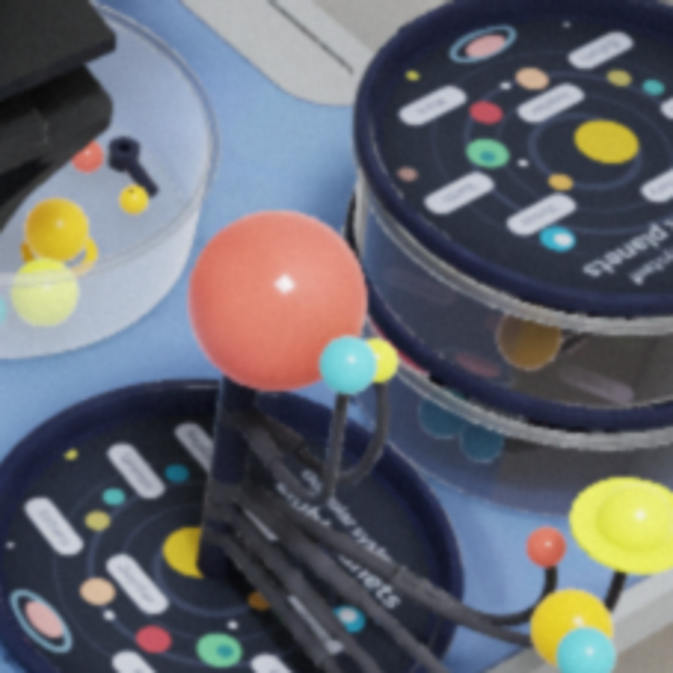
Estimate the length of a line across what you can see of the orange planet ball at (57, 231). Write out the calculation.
Actual size ≈ 1.8 cm
Edges: (24, 231), (88, 231)
Size in pixels = 88 - 24 = 64 px
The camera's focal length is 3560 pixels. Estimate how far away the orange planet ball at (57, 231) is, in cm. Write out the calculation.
Distance = focal length · actual size / size in pixels = 3560 · 1.8 / 64 = 100.1 cm
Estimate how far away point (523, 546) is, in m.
0.93
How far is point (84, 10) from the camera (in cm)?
87.9
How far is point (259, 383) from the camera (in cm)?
83.3
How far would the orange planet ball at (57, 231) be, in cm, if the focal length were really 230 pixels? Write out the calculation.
Distance = focal length · actual size / size in pixels = 230 · 1.8 / 64 = 6.5 cm
